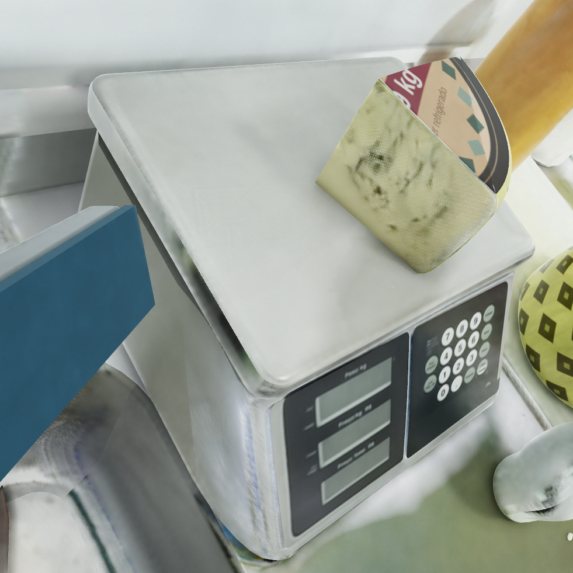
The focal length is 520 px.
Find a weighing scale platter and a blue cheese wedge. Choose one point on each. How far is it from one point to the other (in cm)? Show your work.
Weighing scale platter: at (271, 236), depth ≈ 32.1 cm
Blue cheese wedge: at (424, 177), depth ≈ 31.3 cm
Difference in the image plane ≈ 10.1 cm
Depth difference = 32.1 − 31.3 = 0.8 cm
Straight-line distance = √(difference in the image plane² + depth difference²) = √(10.1² + 0.8²) = 10.1 cm
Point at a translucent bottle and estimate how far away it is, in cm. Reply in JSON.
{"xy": [537, 485], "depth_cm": 44.5}
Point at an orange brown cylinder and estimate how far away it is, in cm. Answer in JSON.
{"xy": [537, 100], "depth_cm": 57.4}
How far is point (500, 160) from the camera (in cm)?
31.2
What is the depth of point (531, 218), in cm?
72.7
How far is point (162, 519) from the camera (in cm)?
46.6
